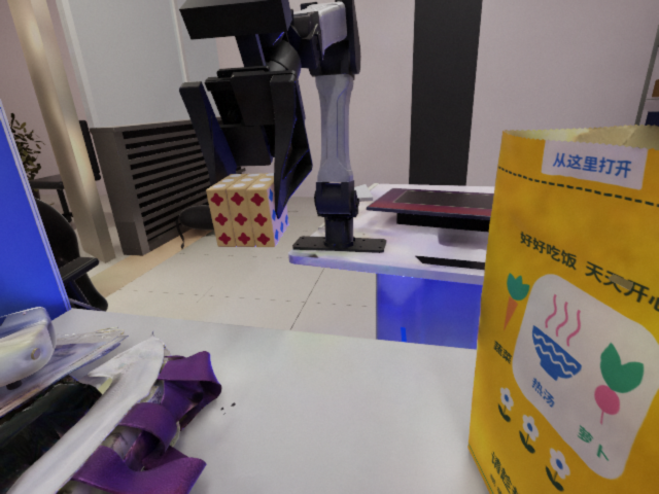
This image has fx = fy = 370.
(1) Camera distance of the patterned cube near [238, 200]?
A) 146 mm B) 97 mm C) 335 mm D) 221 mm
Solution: C) 335 mm
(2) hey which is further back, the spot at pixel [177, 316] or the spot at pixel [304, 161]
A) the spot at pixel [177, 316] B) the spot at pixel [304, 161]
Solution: A) the spot at pixel [177, 316]
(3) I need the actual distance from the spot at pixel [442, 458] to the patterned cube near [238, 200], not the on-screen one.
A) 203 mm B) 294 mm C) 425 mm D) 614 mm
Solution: B) 294 mm
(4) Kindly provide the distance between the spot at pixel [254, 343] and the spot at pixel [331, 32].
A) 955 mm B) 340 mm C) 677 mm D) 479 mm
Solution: D) 479 mm
